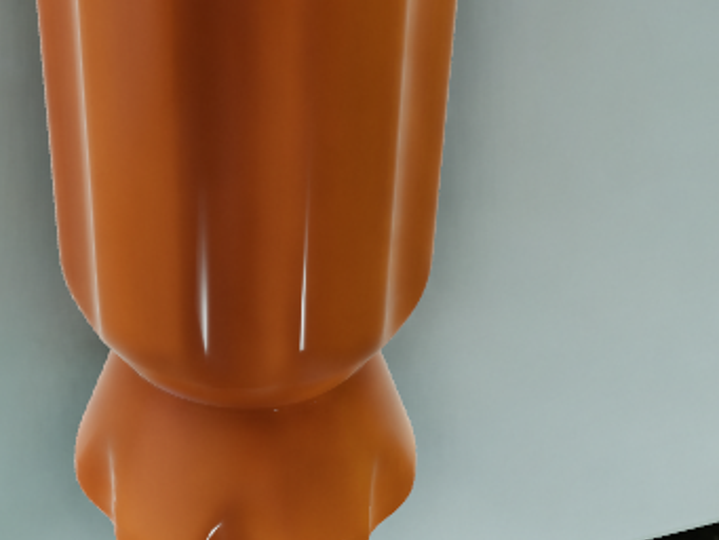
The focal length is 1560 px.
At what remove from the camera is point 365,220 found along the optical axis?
111 mm

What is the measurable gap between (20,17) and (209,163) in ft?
0.110

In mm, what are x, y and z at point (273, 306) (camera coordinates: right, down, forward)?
(-6, 3, 112)

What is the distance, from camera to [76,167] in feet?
0.375

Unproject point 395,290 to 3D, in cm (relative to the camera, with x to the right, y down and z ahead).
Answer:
(0.3, 0.2, 12.0)

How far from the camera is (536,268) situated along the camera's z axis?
149 millimetres

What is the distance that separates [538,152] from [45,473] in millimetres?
60

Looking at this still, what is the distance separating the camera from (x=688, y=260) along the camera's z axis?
0.490 feet

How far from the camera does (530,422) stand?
6.28 inches

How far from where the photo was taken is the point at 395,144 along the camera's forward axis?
0.358ft

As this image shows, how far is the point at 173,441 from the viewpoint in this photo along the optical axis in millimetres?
124

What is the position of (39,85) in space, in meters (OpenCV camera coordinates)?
(-0.028, -0.016, 0.134)

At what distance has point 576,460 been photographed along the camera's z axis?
16.3cm

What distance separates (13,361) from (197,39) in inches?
2.37

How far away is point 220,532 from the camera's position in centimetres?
12.6
